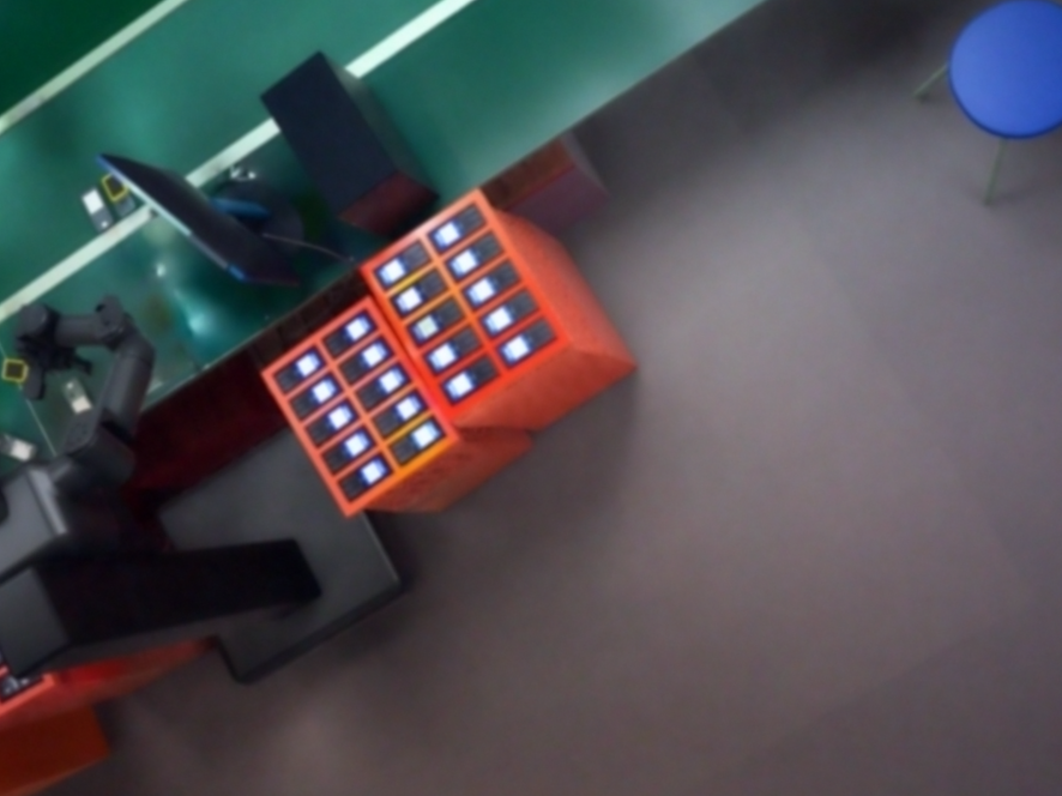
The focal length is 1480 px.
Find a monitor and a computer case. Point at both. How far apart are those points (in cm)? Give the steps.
Monitor: at (270, 260), depth ~ 330.0 cm
Computer case: at (331, 151), depth ~ 317.7 cm
Offset across the image ~ 27.3 cm
Depth offset = 330.0 - 317.7 = 12.3 cm
Total distance = sqrt(offset across the image**2 + depth offset**2) = sqrt(27.3**2 + 12.3**2) = 29.9 cm
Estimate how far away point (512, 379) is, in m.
3.255
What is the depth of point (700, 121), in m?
4.053
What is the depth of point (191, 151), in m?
3.608
